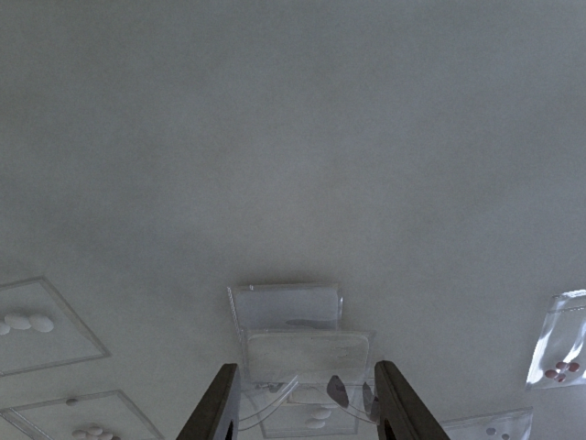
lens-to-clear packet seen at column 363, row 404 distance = 93 millimeters.
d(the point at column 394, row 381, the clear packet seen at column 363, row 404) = 16 millimeters.
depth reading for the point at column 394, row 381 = 85 millimeters.
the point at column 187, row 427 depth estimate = 70 millimeters.
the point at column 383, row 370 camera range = 90 millimeters.
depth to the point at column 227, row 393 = 81 millimeters.
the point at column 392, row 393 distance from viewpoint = 80 millimeters.
